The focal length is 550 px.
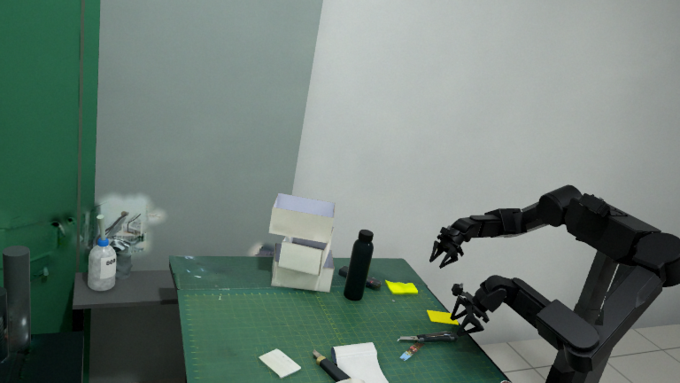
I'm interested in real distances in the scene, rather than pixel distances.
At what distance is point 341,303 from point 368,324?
0.131 m

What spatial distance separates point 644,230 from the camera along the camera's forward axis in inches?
63.63

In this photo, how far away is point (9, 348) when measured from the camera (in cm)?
163.7

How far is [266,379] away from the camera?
4.684ft

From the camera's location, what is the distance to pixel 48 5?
1.721m

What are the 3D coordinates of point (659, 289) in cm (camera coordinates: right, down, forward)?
(88.1, 27.0, 151.3)

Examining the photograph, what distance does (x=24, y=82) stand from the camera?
177.7cm

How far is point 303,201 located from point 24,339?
95.5cm

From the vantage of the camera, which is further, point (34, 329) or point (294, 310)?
point (34, 329)

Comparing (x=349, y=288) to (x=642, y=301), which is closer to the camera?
(x=642, y=301)

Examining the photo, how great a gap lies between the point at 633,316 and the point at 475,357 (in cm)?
46.6

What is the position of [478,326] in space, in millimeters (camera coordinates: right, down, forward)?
(413, 402, 1631)

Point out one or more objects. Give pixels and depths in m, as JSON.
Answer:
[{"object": "white rectangular slab", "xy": [269, 360], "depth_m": 1.491}, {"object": "plain cardboard box", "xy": [286, 221], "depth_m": 1.799}, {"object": "translucent glue bottle", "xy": [107, 260], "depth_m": 1.952}, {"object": "flat yellow rectangle", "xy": [433, 315], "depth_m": 1.871}, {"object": "black bottle", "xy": [355, 273], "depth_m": 1.829}]

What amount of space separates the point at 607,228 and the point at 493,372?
56.4 centimetres

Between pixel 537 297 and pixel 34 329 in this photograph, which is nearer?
pixel 537 297

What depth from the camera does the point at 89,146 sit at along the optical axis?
1.927 metres

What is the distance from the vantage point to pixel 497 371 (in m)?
1.638

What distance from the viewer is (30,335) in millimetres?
1670
